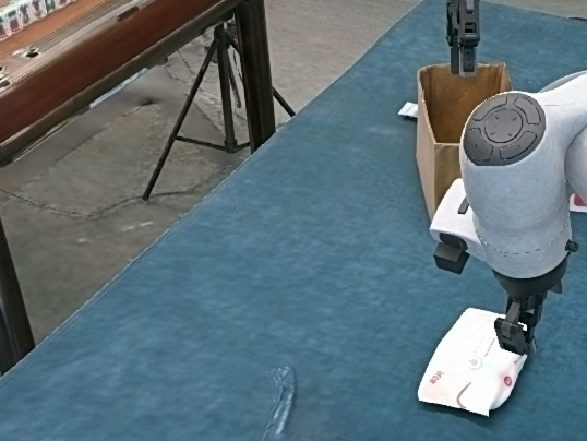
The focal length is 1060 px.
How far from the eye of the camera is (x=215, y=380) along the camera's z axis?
127.1cm

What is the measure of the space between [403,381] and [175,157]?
2007mm

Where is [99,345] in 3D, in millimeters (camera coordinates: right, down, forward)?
(-236, 155, 1337)

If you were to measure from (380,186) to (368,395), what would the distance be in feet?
1.495

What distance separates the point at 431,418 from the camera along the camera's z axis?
1.195 meters

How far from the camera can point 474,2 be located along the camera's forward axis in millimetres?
1383

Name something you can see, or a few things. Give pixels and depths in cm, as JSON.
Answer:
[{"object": "white wet wipes pack", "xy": [469, 364], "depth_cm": 122.6}]

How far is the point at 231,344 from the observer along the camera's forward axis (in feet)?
4.343

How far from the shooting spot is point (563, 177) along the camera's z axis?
0.889 metres

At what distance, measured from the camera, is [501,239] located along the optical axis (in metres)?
0.924

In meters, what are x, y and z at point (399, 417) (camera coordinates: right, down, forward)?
(0.121, 0.226, 1.199)

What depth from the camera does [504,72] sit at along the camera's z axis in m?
1.556

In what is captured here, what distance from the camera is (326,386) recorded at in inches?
49.19
